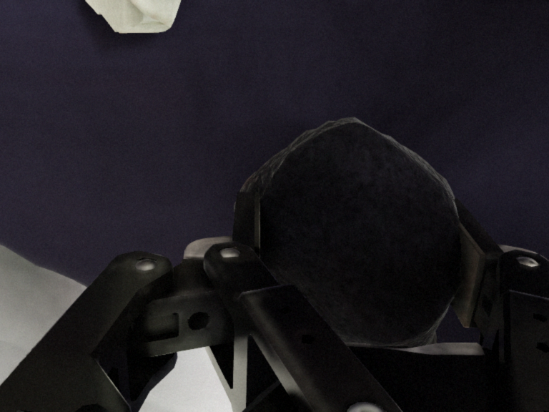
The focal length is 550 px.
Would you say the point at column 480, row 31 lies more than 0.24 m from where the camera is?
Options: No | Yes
No
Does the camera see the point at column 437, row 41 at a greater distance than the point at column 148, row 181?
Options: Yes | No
No
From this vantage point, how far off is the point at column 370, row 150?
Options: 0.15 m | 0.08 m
0.15 m
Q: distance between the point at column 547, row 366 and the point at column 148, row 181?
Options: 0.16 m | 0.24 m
0.16 m
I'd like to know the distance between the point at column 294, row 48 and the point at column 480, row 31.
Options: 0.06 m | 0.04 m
0.06 m
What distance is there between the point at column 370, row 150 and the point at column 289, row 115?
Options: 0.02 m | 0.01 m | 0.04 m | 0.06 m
0.06 m
